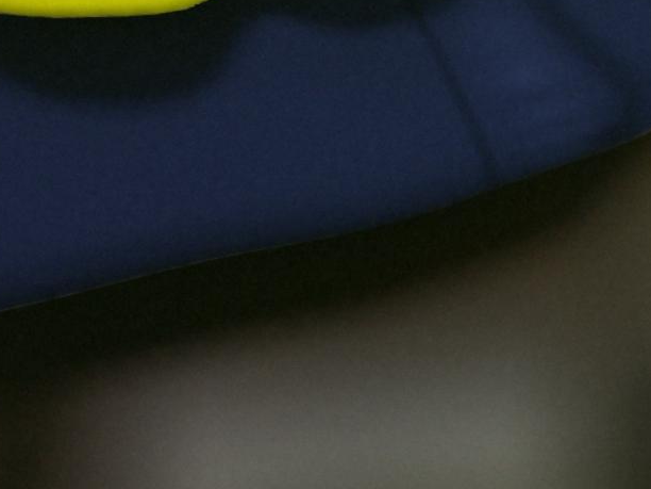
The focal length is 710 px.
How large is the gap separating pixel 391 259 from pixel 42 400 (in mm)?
58

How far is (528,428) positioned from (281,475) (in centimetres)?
3.7

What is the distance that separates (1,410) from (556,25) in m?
0.096

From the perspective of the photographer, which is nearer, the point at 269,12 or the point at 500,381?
the point at 269,12

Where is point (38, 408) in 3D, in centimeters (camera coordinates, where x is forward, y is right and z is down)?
(10.8, -4.3, 2.5)

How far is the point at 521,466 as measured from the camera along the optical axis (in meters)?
0.103

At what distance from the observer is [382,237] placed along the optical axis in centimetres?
11.9

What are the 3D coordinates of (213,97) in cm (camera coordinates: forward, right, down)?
(8.3, -1.3, -1.7)

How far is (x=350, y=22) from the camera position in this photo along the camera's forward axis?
0.287ft

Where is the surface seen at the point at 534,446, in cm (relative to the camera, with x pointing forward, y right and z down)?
(10.4, 3.0, 2.9)

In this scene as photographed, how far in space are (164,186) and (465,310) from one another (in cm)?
5.4

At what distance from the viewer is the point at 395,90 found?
3.38 inches

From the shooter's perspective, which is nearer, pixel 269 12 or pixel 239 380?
pixel 269 12

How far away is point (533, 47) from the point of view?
8.9cm

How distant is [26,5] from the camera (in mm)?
68

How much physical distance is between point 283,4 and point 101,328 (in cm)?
5.8

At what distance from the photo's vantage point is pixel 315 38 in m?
0.086

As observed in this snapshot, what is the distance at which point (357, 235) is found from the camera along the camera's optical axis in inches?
4.69

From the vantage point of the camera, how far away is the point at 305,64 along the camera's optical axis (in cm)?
8.5
